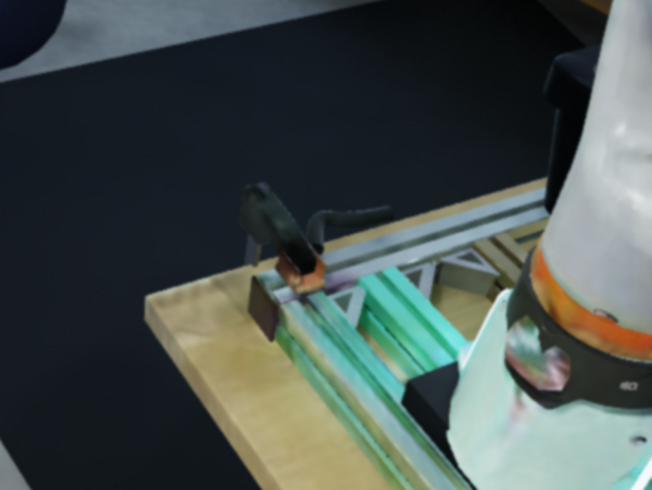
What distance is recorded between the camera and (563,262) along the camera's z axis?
501mm

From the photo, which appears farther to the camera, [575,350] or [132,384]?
[132,384]

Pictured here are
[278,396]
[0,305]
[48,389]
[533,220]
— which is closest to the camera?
[278,396]

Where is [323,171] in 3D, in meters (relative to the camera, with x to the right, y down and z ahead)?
(-0.007, -0.184, 2.316)

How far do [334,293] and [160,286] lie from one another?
118.7 centimetres

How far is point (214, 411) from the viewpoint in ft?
2.315

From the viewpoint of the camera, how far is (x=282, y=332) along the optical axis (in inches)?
28.87

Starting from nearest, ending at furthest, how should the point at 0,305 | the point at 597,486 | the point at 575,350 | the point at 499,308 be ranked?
the point at 575,350 < the point at 597,486 < the point at 499,308 < the point at 0,305

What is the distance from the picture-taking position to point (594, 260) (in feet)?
1.576

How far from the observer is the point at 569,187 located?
1.636 ft

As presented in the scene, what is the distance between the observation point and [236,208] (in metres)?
2.135

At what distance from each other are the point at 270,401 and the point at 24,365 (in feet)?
3.592

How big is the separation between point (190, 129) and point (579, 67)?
1.674 meters

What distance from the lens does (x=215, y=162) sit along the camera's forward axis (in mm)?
2265

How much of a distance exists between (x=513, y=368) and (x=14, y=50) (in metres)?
2.038

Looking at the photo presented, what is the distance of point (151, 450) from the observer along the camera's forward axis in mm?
1573

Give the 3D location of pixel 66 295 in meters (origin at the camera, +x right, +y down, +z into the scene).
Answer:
(-0.501, 0.097, 1.826)

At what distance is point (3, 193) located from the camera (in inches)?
80.11

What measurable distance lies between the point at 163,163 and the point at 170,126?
168 mm

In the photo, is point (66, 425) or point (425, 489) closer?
point (425, 489)

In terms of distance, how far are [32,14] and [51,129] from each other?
0.913ft

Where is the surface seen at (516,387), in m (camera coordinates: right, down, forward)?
(0.115, 0.086, 0.552)

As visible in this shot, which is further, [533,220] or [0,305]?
[0,305]
